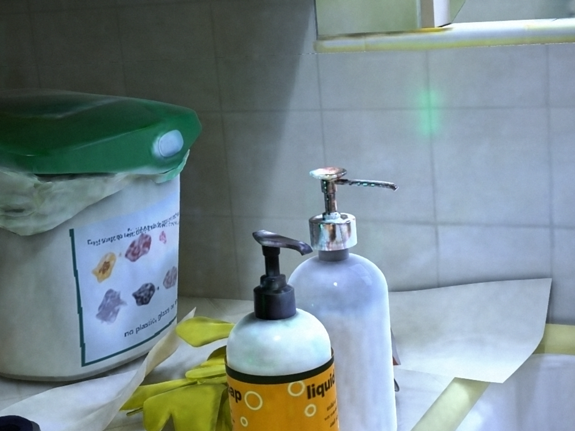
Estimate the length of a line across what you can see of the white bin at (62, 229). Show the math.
Actual size ≈ 25.2 cm
Edges: (74, 91), (74, 379)
Apparent size = 379 - 91 = 288 px
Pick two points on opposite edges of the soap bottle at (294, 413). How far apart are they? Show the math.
Actual size ≈ 6.8 cm
Edges: (231, 418), (337, 411)
Apparent size = √((337 - 231)² + (418 - 411)²) = 106 px
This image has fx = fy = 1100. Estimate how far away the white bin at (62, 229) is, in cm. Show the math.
Distance = focal length · actual size / apparent size = 1100 · 25.2 / 288 = 96.2 cm
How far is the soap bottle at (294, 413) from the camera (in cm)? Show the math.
Distance = focal length · actual size / apparent size = 1100 · 6.8 / 106 = 70.6 cm
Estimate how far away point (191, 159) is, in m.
1.133
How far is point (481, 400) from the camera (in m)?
0.914
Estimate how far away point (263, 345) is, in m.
0.671
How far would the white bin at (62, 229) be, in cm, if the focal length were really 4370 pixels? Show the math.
Distance = focal length · actual size / apparent size = 4370 · 25.2 / 288 = 382.4 cm
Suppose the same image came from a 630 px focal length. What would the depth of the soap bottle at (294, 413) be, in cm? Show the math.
Distance = focal length · actual size / apparent size = 630 · 6.8 / 106 = 40.4 cm
